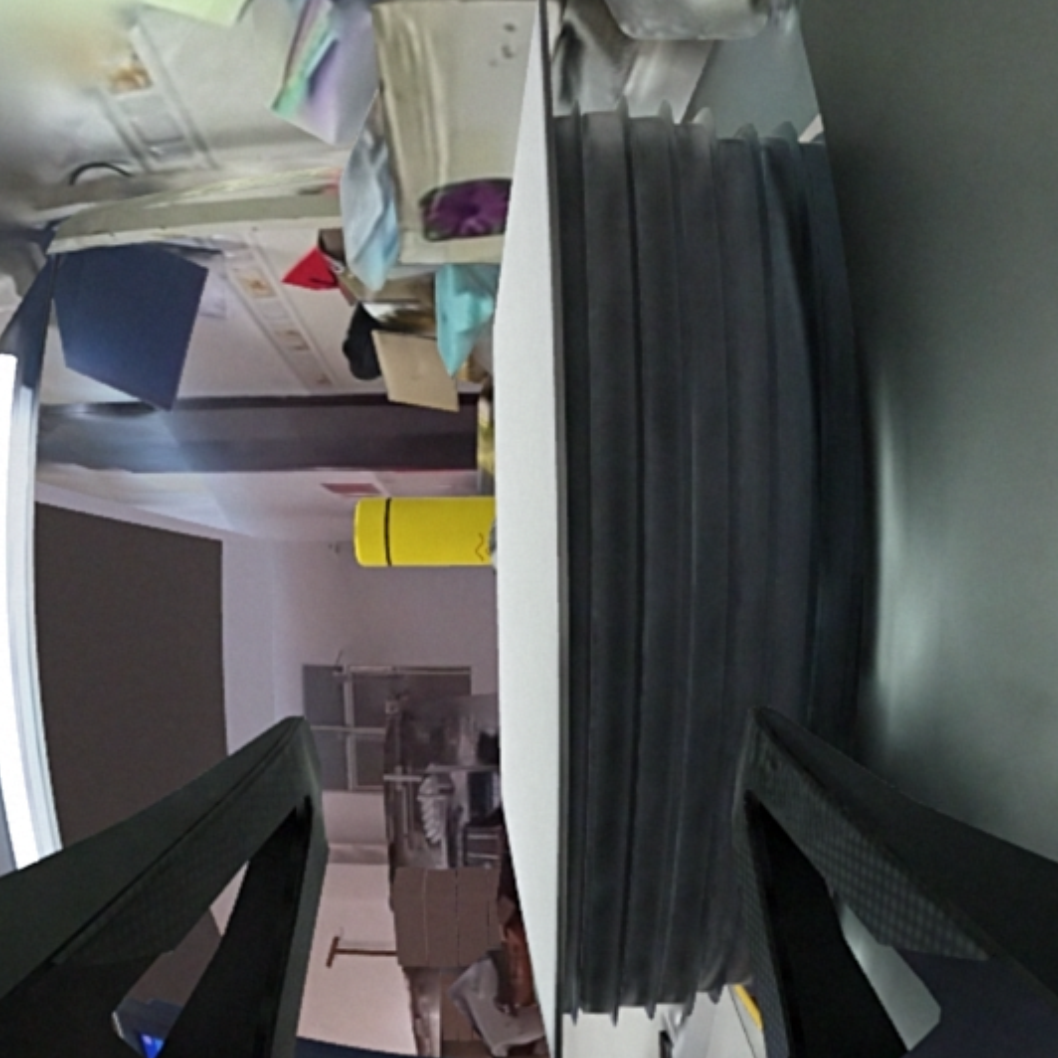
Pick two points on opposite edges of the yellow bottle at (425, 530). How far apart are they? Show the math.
True size ≈ 5.9 cm
Endpoints: (425, 497), (425, 564)
Size in the image = 564 - 497 = 67 px
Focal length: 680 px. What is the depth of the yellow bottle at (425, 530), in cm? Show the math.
Depth = focal length * true size / size in the image = 680 * 5.9 / 67 = 59.9 cm
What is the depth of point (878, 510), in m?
0.10
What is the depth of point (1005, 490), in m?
0.07
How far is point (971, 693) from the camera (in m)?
0.08
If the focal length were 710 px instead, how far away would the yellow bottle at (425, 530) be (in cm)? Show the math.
Depth = focal length * true size / size in the image = 710 * 5.9 / 67 = 62.5 cm
